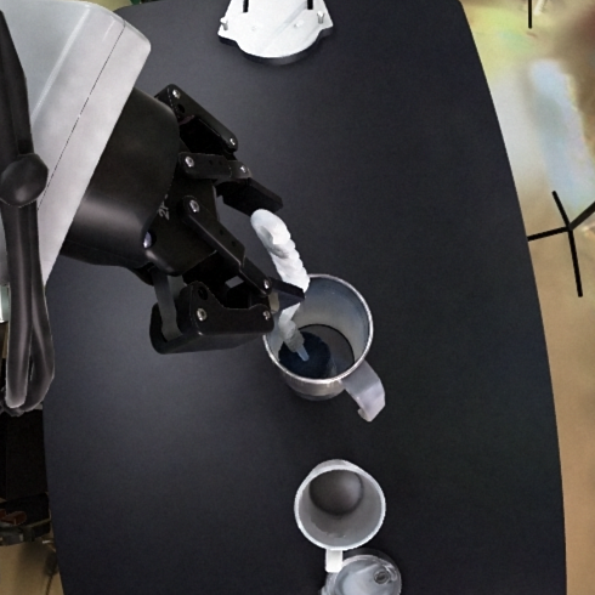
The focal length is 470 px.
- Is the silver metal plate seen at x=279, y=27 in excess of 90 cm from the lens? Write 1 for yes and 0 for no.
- 0
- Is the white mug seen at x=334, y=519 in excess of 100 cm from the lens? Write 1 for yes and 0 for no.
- 0
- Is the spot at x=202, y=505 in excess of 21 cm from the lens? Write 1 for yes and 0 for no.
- 1
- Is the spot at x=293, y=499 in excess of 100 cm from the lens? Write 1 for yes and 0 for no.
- 0
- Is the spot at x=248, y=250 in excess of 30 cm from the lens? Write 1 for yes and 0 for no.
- 1
